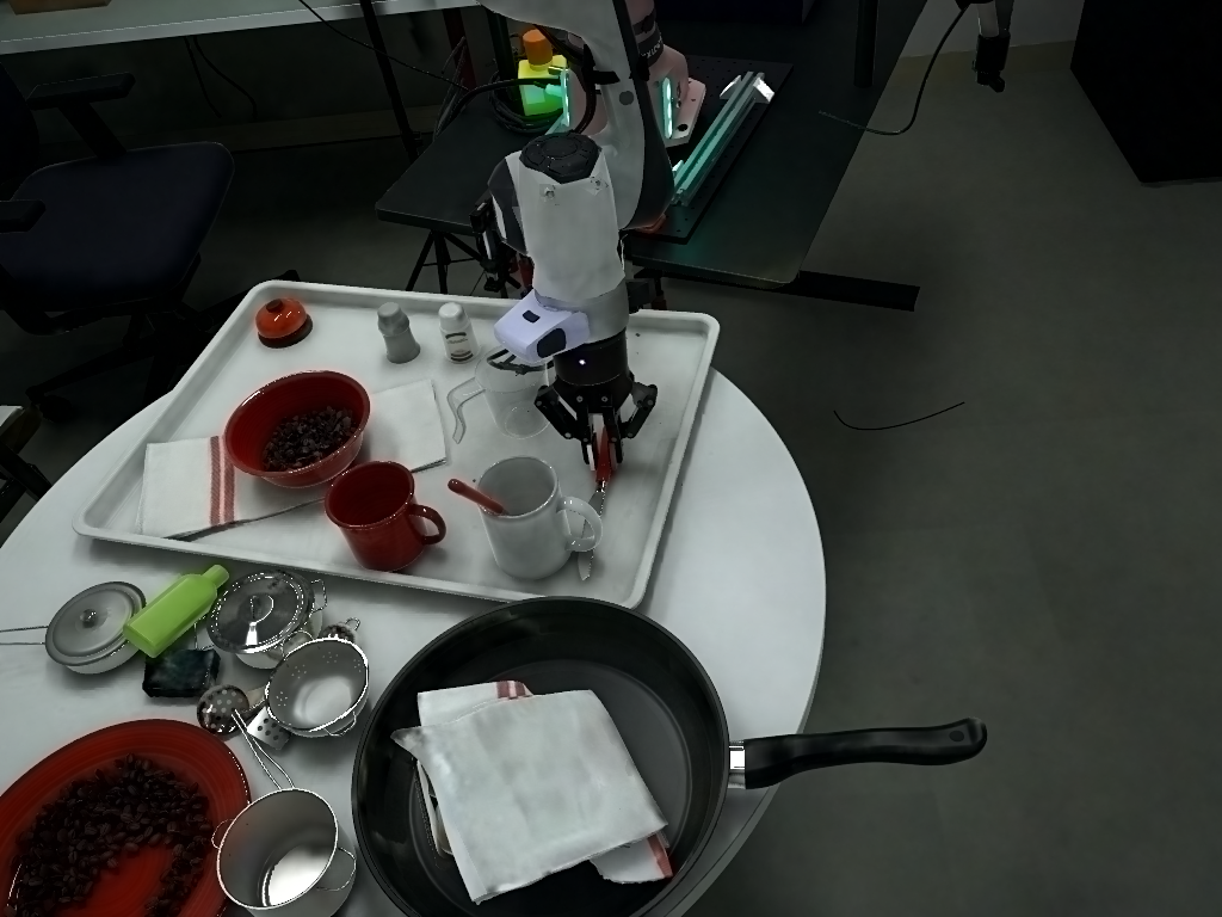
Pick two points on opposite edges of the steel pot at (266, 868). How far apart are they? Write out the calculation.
True span ≈ 10.4 cm
Edge pixels: (218, 852), (355, 852)
Span in pixels = 355 − 218 = 137 px
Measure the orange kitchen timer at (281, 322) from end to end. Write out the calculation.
True span ≈ 6.9 cm
Edge pixels: (257, 335), (305, 311)
Span in pixels = √((305 − 257)² + (335 − 311)²) = 54 px
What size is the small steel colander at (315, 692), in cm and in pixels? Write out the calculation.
True span ≈ 9.5 cm
Edge pixels: (301, 735), (334, 637)
Span in pixels = √((334 − 301)² + (735 − 637)²) = 103 px
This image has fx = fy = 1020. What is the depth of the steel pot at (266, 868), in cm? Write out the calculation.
Depth = focal length × true span / span in pixels = 1020 × 10.4 / 137 = 77.4 cm
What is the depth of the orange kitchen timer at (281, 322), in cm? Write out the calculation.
Depth = focal length × true span / span in pixels = 1020 × 6.9 / 54 = 130.3 cm
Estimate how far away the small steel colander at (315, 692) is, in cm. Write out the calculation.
Depth = focal length × true span / span in pixels = 1020 × 9.5 / 103 = 94.1 cm
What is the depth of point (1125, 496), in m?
1.902
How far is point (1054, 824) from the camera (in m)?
1.508
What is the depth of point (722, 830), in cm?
82.6
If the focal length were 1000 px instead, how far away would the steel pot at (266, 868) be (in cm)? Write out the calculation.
Depth = focal length × true span / span in pixels = 1000 × 10.4 / 137 = 75.9 cm
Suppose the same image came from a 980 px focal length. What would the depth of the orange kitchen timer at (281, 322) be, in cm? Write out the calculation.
Depth = focal length × true span / span in pixels = 980 × 6.9 / 54 = 125.2 cm
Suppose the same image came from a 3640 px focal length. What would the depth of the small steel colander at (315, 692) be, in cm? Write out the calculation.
Depth = focal length × true span / span in pixels = 3640 × 9.5 / 103 = 335.7 cm
